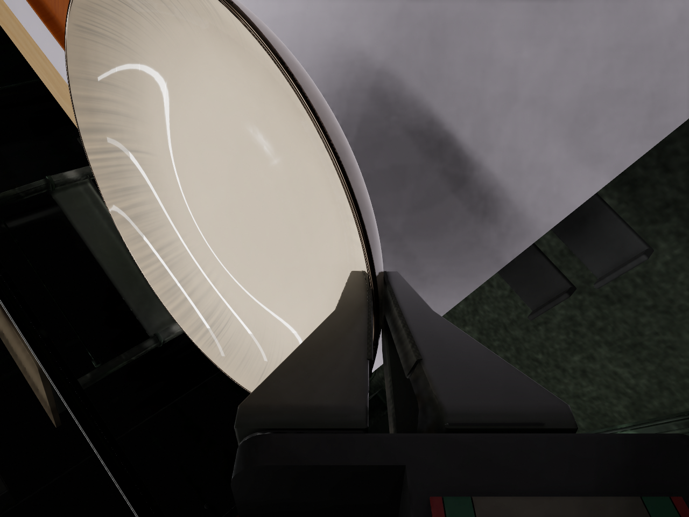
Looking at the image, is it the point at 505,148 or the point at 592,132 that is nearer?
the point at 592,132

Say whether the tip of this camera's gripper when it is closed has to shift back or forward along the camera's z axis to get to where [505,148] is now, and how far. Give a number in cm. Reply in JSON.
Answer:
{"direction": "forward", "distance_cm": 4.7}

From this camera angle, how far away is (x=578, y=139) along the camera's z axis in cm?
17.6

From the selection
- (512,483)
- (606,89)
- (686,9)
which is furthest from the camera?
(606,89)

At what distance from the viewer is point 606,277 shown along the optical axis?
0.724ft

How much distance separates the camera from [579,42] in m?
0.163

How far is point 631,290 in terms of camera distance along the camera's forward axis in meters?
0.840

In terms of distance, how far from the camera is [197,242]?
24.6 cm

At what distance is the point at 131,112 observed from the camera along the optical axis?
8.59 inches

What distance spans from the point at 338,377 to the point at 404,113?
17.1 cm

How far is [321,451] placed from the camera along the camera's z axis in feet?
0.224

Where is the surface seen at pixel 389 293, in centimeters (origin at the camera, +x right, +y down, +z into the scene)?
(1.2, 0.9, 12.6)

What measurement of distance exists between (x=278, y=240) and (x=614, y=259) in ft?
0.510

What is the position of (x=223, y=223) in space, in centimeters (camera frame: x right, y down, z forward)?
(-5.6, -1.6, 22.2)

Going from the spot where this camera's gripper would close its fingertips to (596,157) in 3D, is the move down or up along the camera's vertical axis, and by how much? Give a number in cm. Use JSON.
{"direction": "up", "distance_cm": 4.6}

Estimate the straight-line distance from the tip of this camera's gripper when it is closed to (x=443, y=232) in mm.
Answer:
99

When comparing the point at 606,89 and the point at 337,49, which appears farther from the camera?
the point at 337,49

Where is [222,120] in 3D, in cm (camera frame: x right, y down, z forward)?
(-4.8, -5.4, 18.5)

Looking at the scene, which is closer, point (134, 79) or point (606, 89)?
point (606, 89)

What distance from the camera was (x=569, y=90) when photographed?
17.2 centimetres

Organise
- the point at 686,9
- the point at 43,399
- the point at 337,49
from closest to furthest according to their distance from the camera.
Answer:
the point at 686,9, the point at 337,49, the point at 43,399

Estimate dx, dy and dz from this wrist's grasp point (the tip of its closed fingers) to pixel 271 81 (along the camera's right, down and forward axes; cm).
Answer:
(-3.3, -6.6, 0.2)

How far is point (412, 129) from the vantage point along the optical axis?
8.90 inches

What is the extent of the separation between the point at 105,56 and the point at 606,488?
219 mm

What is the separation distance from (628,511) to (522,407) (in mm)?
18

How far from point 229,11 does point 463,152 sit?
11.7 centimetres
